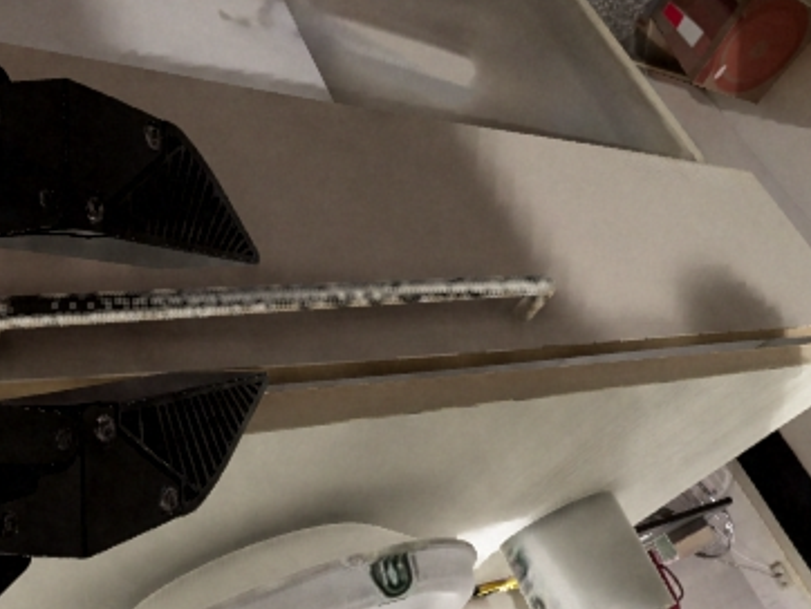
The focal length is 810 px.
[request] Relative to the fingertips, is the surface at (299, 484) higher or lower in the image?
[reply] lower
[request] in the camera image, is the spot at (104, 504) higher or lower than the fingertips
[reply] lower
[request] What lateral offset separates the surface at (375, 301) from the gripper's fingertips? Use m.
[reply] right: 0.017
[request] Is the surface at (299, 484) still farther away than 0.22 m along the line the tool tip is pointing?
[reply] nope
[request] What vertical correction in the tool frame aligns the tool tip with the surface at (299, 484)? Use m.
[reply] down: 0.064
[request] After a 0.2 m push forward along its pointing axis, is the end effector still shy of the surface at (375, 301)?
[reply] nope
